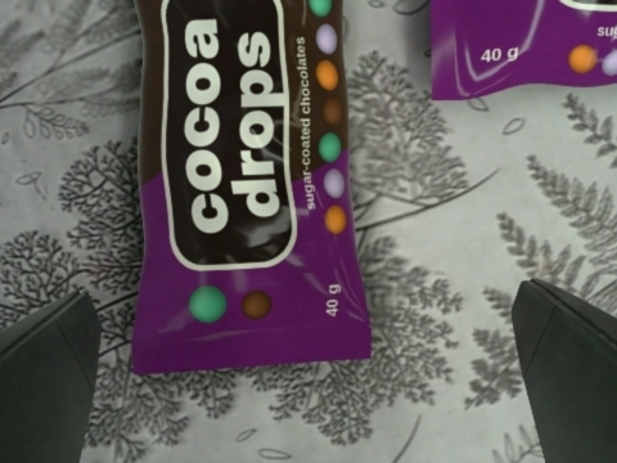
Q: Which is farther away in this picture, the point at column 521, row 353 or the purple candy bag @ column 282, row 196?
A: purple candy bag @ column 282, row 196
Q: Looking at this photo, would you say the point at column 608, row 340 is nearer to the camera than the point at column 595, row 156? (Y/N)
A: Y.
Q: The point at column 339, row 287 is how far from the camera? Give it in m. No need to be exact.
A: 0.21
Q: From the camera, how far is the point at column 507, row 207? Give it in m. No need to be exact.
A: 0.23
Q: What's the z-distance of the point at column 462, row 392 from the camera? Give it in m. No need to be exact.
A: 0.23
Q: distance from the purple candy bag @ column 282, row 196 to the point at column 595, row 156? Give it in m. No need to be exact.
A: 0.09
